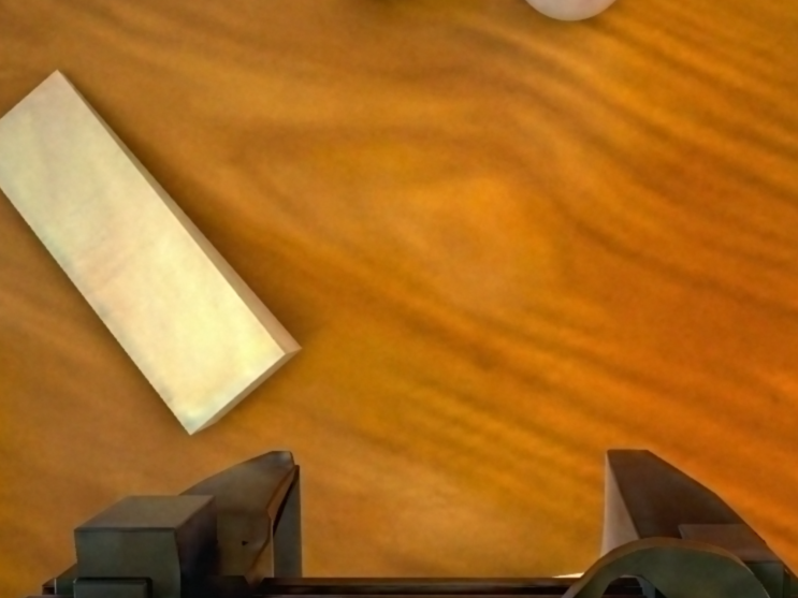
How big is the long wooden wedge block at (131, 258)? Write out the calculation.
True span: about 9.3 cm
Edges: (5, 113), (248, 393)
Span in the image = sqrt((248 - 5)^2 + (393 - 113)^2) = 371 px
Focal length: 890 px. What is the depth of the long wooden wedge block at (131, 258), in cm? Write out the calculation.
Distance = focal length * true span / span in the image = 890 * 9.3 / 371 = 22.3 cm
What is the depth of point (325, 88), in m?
0.221
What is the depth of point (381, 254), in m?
0.224
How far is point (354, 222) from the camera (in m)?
0.223
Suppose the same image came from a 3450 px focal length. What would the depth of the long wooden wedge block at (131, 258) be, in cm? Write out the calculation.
Distance = focal length * true span / span in the image = 3450 * 9.3 / 371 = 86.5 cm
